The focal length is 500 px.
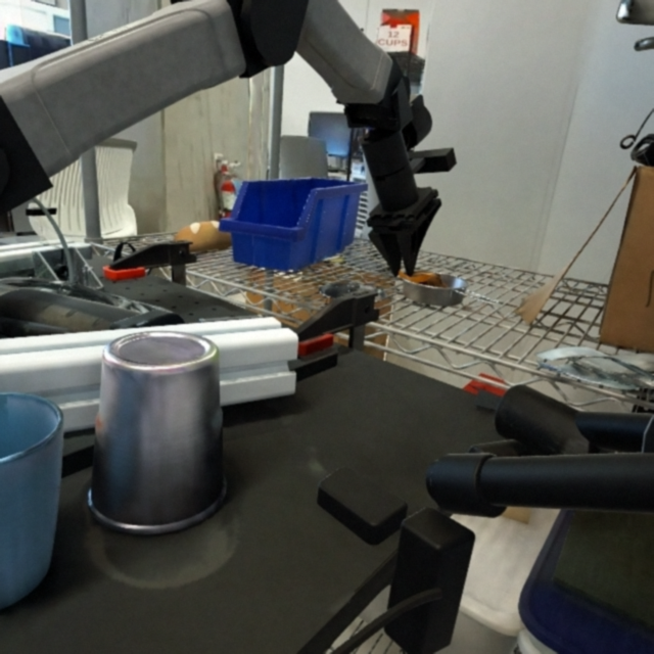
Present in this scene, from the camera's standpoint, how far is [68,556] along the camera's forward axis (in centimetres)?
19.2

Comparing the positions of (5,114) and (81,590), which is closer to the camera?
(81,590)

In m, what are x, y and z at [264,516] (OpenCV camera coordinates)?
(-0.028, 0.084, 0.224)

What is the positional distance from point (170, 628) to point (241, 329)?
16.6 cm

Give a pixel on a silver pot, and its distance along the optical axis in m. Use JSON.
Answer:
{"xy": [430, 294], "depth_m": 0.699}

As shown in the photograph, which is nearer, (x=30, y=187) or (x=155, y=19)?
(x=30, y=187)

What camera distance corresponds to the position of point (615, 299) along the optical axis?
1.949 ft

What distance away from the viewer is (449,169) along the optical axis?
2.428ft

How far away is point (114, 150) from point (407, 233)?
71.70 inches

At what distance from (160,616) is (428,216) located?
672 mm

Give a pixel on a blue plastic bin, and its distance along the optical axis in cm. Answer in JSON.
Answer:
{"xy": [323, 227], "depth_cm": 89.6}

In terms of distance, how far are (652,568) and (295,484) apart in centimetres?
80.3

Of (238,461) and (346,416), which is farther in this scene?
(346,416)

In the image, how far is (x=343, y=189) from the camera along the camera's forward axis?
913 mm

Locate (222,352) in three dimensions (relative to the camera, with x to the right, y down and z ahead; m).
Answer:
(-0.057, 0.014, 0.273)

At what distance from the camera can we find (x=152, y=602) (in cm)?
17.7

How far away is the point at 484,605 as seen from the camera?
29.11 inches

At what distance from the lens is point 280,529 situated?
217mm

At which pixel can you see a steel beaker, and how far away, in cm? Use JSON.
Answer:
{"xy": [170, 480], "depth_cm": 20.3}

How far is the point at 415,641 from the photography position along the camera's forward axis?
0.213 metres

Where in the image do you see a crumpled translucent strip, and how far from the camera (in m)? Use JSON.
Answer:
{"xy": [604, 370], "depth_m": 0.520}

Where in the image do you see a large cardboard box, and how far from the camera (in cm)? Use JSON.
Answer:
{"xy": [617, 329], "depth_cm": 59.9}
